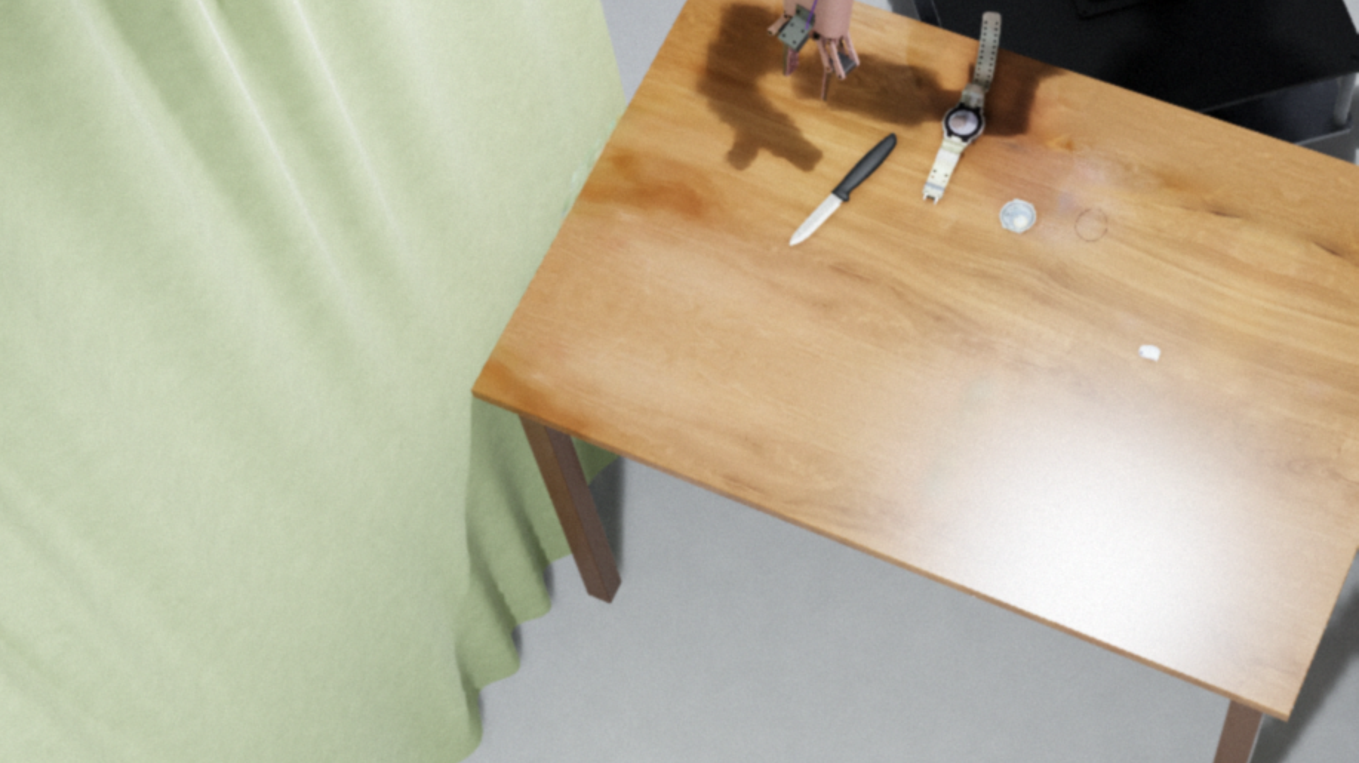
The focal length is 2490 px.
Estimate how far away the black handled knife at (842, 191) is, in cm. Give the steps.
True size ≈ 18.9 cm
Edge pixels: (798, 242), (894, 134)
Size in the image = √((894 − 798)² + (242 − 134)²) = 144 px
Depth = focal length × true size ÷ size in the image = 2490 × 18.9 ÷ 144 = 326.8 cm
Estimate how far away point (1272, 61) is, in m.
3.619
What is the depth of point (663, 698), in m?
3.680
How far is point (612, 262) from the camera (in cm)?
314.3
